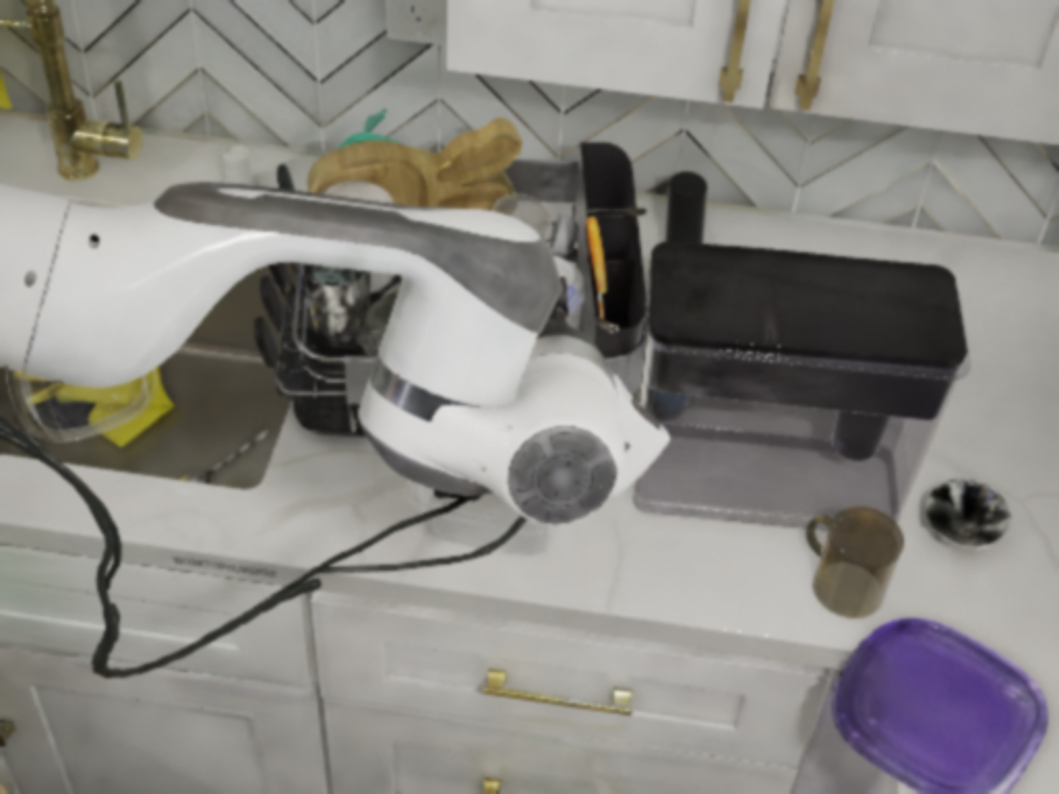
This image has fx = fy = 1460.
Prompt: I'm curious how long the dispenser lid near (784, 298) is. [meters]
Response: 0.28

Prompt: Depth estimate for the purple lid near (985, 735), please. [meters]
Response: 1.31

